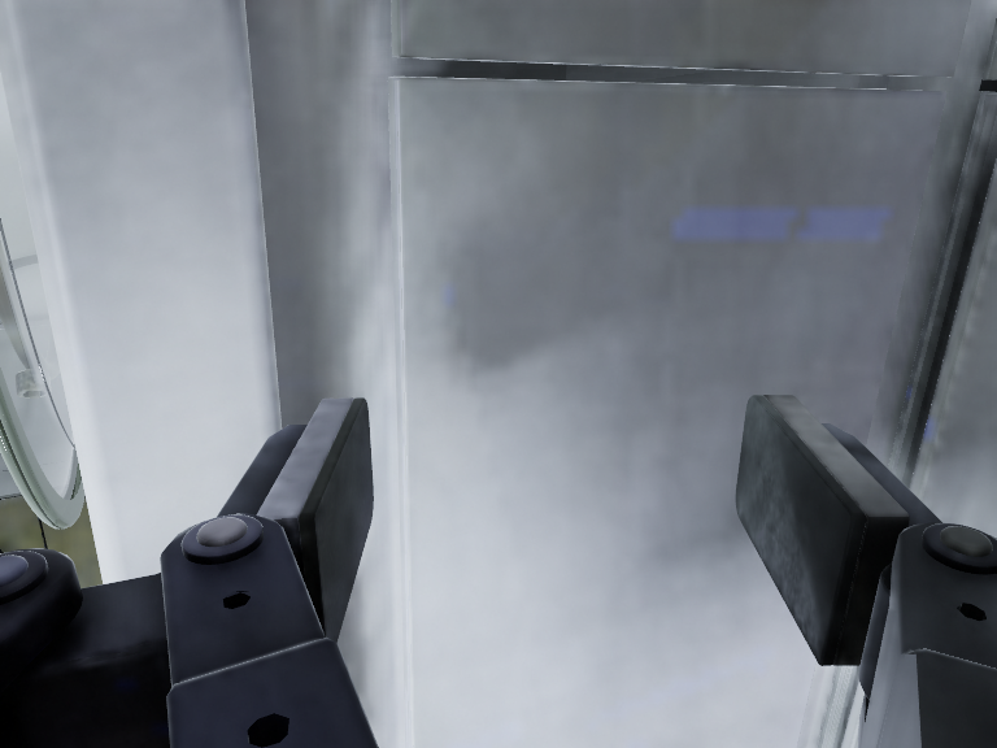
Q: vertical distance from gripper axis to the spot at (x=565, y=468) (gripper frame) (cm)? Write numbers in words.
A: down three centimetres
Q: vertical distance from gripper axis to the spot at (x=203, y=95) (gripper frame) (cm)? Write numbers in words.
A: up five centimetres
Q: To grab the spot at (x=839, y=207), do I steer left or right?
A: right
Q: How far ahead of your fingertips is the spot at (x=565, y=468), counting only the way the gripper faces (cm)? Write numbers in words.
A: five centimetres
